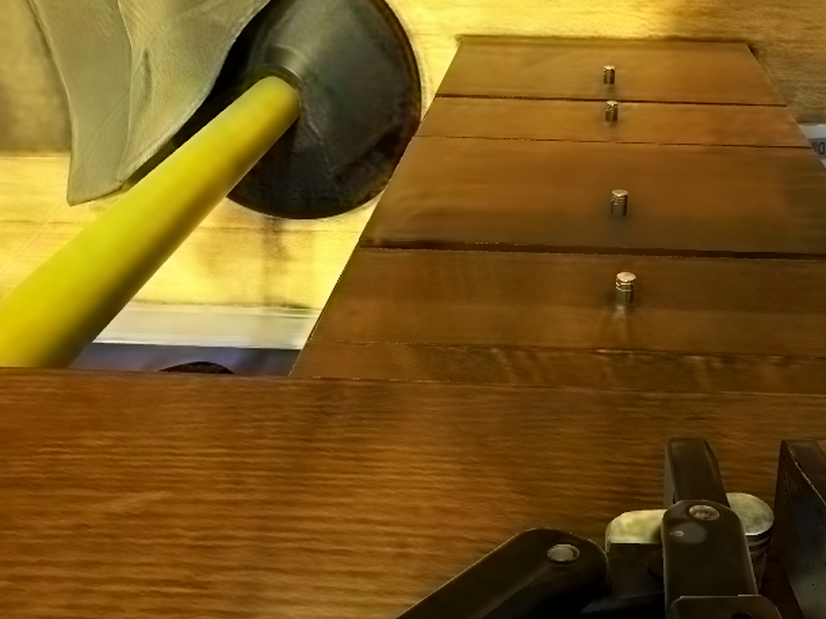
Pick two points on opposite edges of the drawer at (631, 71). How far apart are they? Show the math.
Actual size: about 35.0 cm
Edge pixels: (449, 66), (766, 75)
Apparent size = sqrt((766 - 449)^2 + (75 - 66)^2) = 317 px
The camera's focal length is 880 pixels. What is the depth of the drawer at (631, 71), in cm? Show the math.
Distance = focal length * actual size / apparent size = 880 * 35.0 / 317 = 97.2 cm
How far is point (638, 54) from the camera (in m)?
1.038
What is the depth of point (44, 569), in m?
0.164
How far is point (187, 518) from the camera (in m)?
0.176
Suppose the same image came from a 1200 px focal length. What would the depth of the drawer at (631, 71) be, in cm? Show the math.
Distance = focal length * actual size / apparent size = 1200 * 35.0 / 317 = 132.5 cm
